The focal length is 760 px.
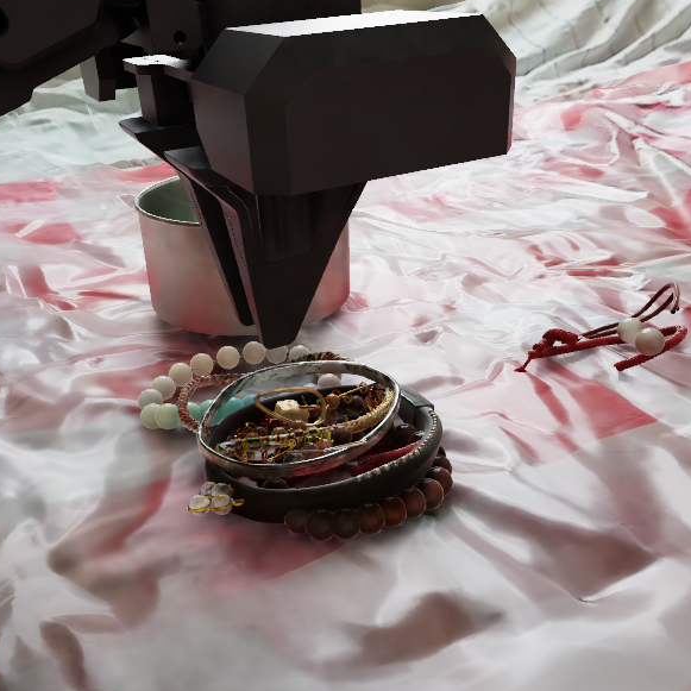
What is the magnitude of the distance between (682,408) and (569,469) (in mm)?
61

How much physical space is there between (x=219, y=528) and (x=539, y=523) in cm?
9.2

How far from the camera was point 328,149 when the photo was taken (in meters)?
0.147

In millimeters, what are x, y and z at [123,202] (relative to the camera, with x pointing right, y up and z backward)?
(-160, 102, -546)

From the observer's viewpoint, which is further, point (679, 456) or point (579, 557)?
point (679, 456)

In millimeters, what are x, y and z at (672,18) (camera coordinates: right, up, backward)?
(344, 344, -835)

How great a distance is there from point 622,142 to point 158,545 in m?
0.560

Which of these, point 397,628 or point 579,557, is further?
point 579,557

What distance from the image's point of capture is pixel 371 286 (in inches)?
15.48

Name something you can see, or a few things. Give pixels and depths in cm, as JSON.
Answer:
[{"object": "black studded bracelet", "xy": [369, 491], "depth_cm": 21.3}, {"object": "beaded bracelet", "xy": [152, 419], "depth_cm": 26.5}, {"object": "brown bead bracelet", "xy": [316, 528], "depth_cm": 21.0}, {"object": "silver bangle", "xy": [250, 381], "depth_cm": 26.8}, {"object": "braided bracelet", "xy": [290, 412], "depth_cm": 25.3}]

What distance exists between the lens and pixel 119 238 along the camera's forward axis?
464 mm

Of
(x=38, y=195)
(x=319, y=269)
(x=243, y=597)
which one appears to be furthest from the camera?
(x=38, y=195)

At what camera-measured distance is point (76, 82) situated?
0.863 meters

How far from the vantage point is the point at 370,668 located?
0.574 ft

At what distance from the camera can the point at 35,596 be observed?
0.642 feet

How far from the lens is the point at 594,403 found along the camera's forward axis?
11.07 inches

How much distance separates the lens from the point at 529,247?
0.428 meters

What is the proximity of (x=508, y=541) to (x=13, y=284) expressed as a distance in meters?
0.301
